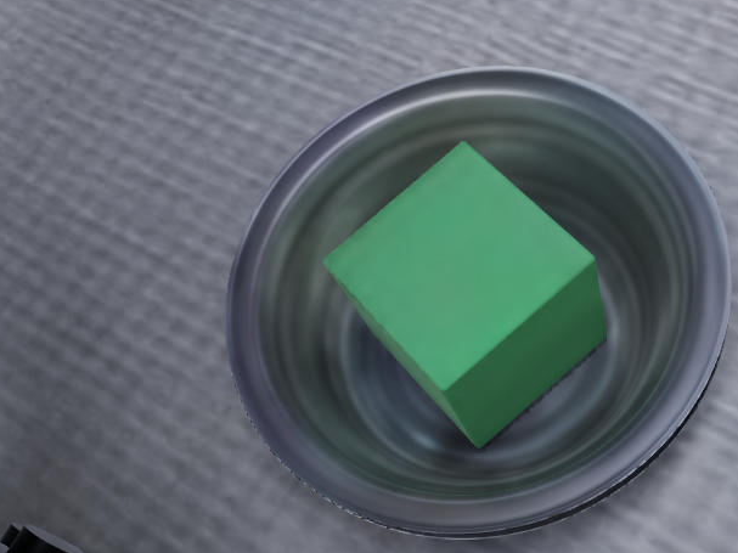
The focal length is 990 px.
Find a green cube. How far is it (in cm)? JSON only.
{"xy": [523, 312], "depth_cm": 23.8}
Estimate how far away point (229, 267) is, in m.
0.34
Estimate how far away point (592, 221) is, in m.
0.29
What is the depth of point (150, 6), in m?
0.40
